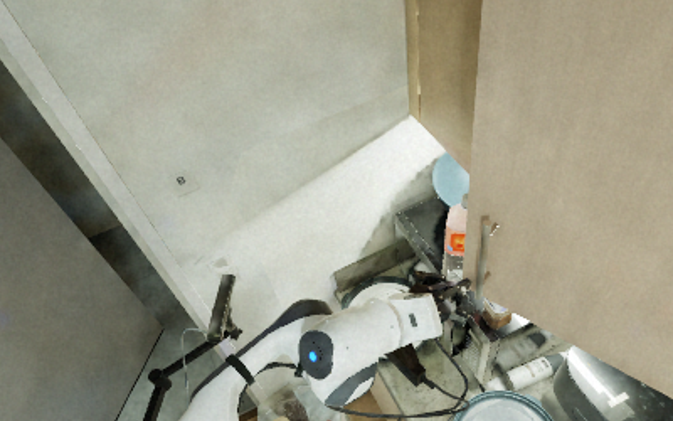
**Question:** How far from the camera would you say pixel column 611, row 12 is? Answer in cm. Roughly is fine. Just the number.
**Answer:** 45

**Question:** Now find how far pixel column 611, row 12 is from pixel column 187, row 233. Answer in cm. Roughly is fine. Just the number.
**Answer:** 101

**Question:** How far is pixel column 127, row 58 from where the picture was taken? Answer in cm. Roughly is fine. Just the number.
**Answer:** 92

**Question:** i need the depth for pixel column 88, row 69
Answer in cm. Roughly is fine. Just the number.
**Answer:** 91

